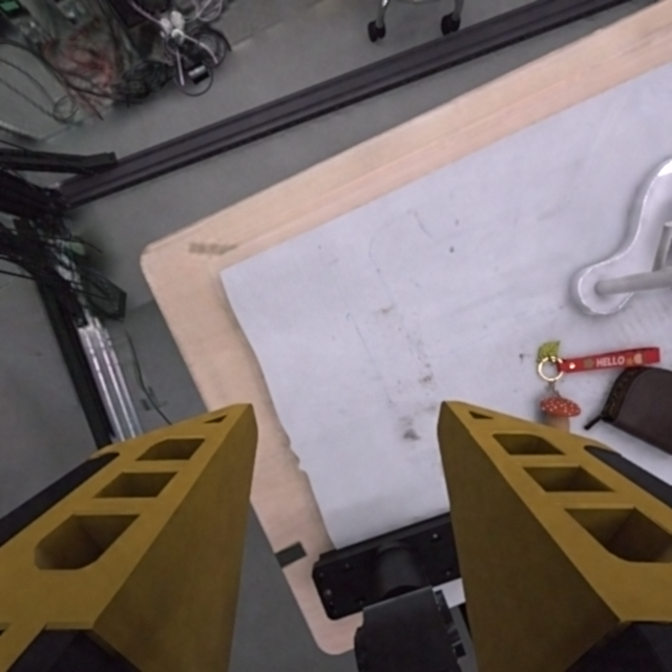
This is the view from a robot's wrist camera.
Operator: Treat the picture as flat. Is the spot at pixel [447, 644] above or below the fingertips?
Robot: Below
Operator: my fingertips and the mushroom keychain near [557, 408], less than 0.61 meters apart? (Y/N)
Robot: Y
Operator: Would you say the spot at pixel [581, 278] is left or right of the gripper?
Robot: Right
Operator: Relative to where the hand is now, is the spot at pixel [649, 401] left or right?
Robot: Right
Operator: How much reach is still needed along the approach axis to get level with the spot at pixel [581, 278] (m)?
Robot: 0.277 meters
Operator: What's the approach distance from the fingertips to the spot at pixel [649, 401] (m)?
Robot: 0.199 meters
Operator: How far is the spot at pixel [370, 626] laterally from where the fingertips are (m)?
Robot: Right by 0.025 meters
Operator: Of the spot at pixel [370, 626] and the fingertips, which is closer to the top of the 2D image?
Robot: The fingertips
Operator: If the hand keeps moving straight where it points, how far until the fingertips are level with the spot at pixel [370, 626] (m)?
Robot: 0.027 meters
